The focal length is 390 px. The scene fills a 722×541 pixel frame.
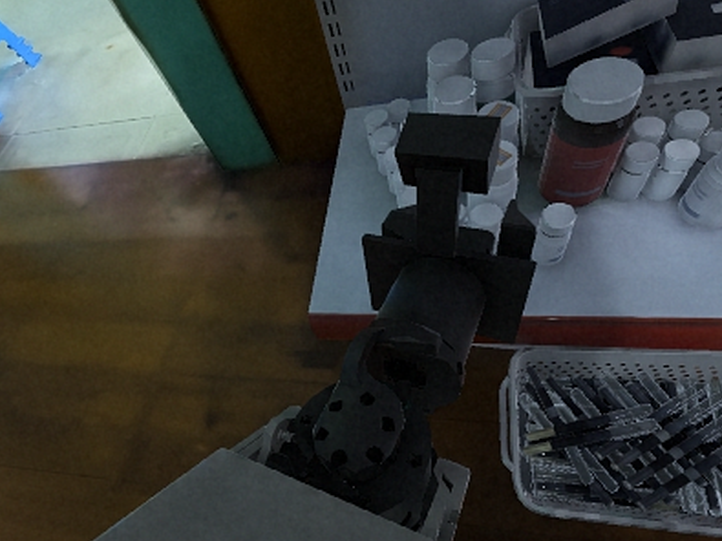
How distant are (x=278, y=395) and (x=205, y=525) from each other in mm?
490

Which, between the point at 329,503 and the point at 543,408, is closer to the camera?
the point at 329,503

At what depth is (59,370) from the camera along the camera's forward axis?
69.4 centimetres

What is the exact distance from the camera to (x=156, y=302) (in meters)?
0.732

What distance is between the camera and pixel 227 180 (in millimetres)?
878

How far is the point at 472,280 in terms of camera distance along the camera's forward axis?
0.226 metres

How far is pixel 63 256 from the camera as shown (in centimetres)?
86.7

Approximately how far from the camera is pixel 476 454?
18.22 inches

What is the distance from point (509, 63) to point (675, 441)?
1.378ft

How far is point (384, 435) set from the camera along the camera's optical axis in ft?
0.469

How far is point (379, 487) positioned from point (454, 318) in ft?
0.317

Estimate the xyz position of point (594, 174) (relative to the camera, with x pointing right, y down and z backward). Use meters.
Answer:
(0.225, -0.084, -0.394)

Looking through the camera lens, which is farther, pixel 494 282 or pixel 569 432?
pixel 569 432

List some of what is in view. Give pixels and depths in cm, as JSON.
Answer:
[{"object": "brown jar", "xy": [567, 169], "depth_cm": 39.7}, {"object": "box", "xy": [620, 2], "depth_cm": 39.8}, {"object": "large white bottle", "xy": [721, 205], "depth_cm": 35.9}]

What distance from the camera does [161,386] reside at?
0.625 metres

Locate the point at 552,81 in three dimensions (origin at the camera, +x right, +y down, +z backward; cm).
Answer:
(19.4, -18.1, -42.9)

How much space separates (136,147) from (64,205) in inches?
8.60

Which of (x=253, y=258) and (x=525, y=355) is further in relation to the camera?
(x=253, y=258)
